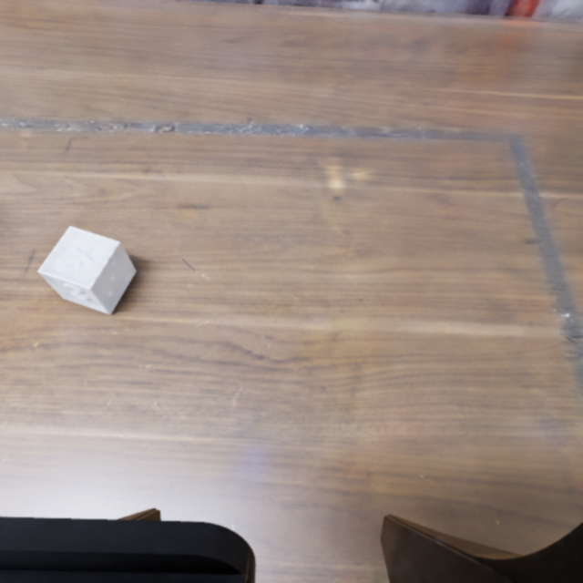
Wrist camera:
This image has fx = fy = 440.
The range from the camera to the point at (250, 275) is 44.3 centimetres.
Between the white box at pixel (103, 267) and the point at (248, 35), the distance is 43.7 centimetres.
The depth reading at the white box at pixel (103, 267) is 38.1 centimetres.
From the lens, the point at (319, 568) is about 32.8 centimetres away.
